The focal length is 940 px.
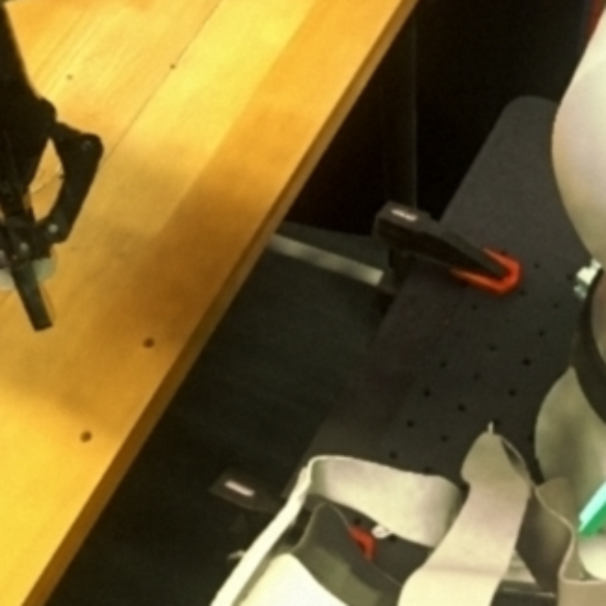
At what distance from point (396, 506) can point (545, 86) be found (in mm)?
988

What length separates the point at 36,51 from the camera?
0.844 meters

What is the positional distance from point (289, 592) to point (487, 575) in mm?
83

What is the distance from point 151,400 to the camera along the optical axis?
2.126ft

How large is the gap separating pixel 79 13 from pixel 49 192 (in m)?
0.194

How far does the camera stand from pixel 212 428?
159.0 centimetres

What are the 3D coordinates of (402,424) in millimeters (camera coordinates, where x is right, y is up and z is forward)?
(66, -82, 618)

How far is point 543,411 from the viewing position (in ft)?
1.834

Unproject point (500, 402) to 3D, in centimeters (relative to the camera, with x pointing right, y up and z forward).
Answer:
(13.2, -6.7, 61.9)

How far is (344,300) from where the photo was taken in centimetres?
170.2

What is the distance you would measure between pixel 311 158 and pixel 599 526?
1.265 ft

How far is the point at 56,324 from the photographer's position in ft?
2.259

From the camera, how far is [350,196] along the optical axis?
1.612m

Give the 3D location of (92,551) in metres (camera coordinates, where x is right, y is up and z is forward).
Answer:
(-0.340, -0.401, 1.493)

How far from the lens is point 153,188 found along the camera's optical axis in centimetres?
74.8

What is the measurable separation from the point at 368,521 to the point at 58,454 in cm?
21.4

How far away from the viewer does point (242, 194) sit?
2.412 feet
